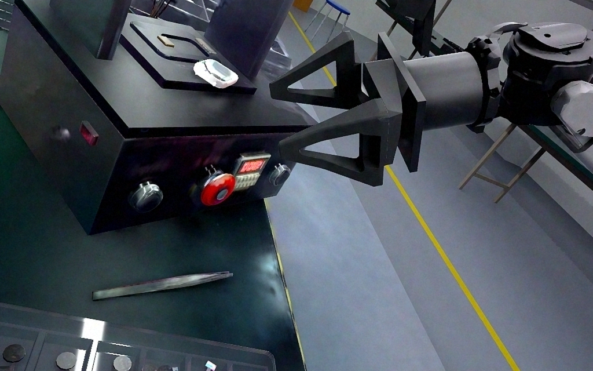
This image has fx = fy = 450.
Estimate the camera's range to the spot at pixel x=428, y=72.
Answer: About 330 mm
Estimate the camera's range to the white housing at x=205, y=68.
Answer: About 480 mm
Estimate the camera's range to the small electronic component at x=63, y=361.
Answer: About 303 mm
